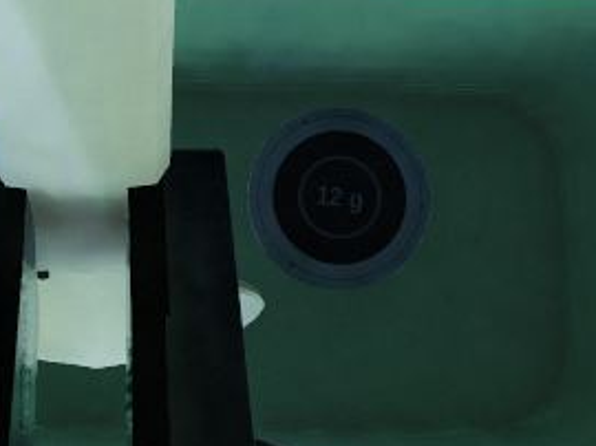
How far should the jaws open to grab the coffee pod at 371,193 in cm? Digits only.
5.0

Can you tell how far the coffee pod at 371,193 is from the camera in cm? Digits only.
37.6

